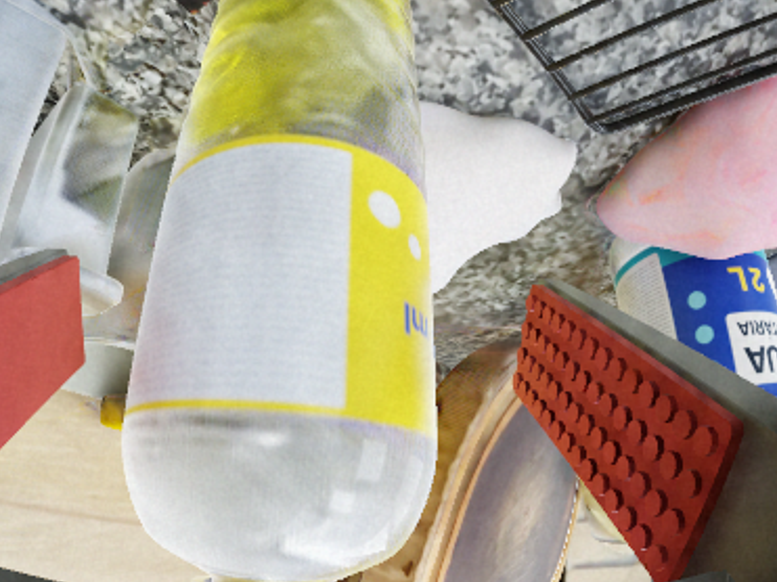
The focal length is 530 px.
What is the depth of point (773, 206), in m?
0.198
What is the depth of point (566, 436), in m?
0.073
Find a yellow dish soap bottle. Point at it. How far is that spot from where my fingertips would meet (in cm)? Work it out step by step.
Where the fingertips would meet: at (300, 306), depth ≈ 10.7 cm
Yellow dish soap bottle: at (311, 285), depth ≈ 8.1 cm
Ahead = object depth - fingertip depth = 8.1 - 10.7 = -2.6 cm
Right of the fingertips ≈ 0.3 cm
Down from the fingertips ≈ -0.4 cm
Total distance = √(ahead² + right² + down²) = √((-2.6)² + 0.3² + (-0.4)²) = 2.6 cm
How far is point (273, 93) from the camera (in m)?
0.098
